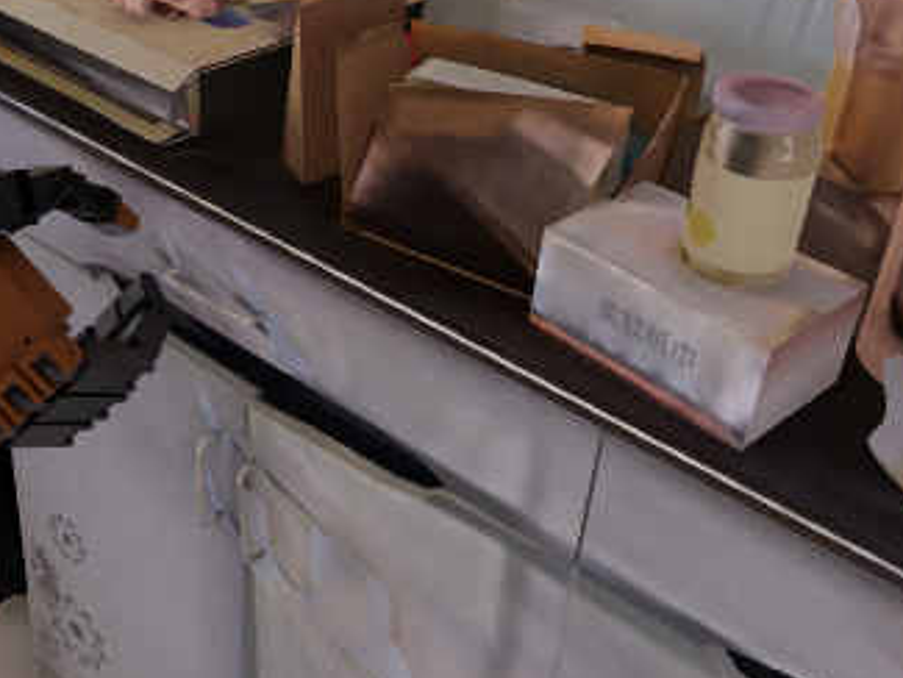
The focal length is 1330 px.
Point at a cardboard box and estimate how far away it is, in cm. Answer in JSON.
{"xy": [493, 170], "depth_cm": 95.1}
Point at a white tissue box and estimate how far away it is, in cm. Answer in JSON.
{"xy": [626, 243], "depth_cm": 87.8}
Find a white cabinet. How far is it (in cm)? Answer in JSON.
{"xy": [259, 298], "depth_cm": 108.4}
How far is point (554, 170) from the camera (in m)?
0.93
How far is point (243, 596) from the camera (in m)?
1.27
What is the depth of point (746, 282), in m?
0.83
